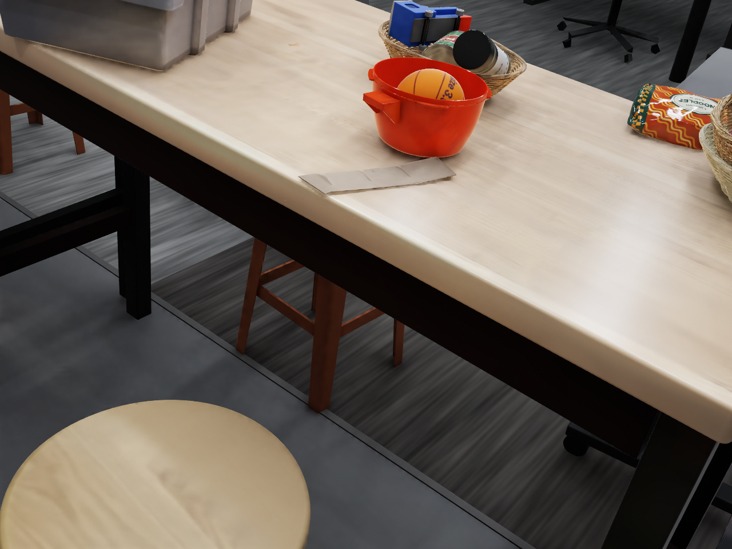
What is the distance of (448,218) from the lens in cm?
86.1

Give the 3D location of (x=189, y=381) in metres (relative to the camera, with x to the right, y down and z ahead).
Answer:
(-0.443, 0.268, 2.091)

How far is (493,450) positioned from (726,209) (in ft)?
3.838

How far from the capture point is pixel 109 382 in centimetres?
205.1

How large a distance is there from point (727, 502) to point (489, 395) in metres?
0.617

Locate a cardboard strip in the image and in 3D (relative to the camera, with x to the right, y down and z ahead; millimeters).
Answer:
[432, 164], at (75, -125, 948)

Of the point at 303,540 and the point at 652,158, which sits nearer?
the point at 303,540

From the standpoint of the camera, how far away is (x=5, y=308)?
2239mm

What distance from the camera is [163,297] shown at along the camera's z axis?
2.369 meters

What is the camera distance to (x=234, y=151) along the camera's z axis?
932 mm

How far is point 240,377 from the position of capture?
212.8 cm

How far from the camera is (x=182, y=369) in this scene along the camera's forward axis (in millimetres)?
2125

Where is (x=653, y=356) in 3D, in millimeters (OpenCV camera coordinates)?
(245, 70, 707)

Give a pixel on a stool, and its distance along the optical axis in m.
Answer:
(330, 323), 1.932 m

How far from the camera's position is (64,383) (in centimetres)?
202.7

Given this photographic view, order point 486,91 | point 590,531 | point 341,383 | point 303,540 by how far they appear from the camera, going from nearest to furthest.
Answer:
point 303,540 < point 486,91 < point 590,531 < point 341,383

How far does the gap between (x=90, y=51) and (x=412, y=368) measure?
136.1 centimetres

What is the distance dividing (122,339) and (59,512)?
1.353 metres

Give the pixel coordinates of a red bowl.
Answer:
(425,133)

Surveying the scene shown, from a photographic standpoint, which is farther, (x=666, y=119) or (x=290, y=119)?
(x=666, y=119)
